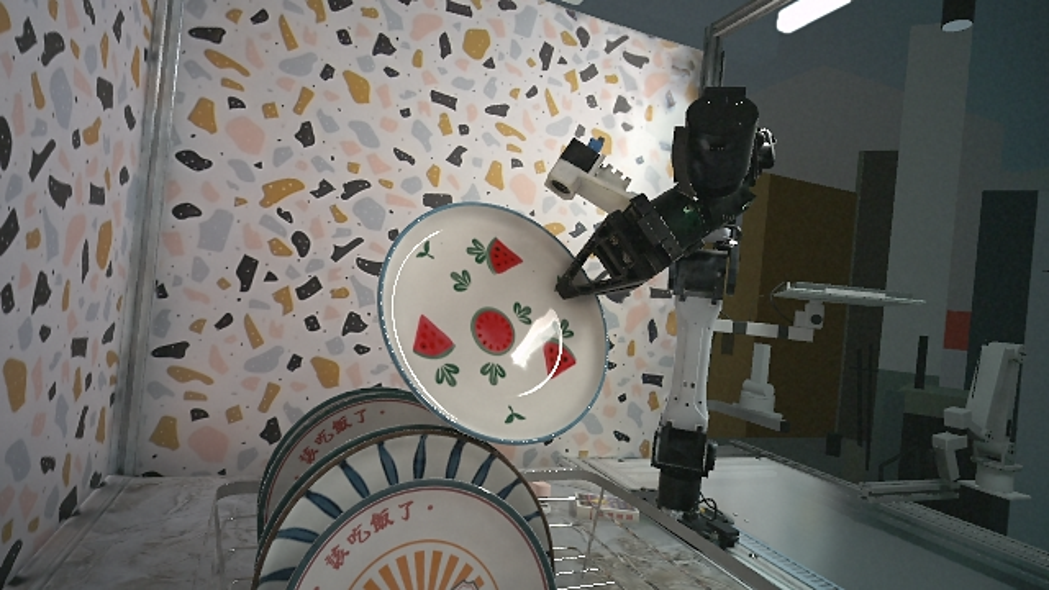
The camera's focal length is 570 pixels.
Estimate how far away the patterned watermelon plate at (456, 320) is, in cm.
45.6
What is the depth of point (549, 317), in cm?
50.2
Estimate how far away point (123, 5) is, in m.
0.736
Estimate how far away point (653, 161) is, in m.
1.260
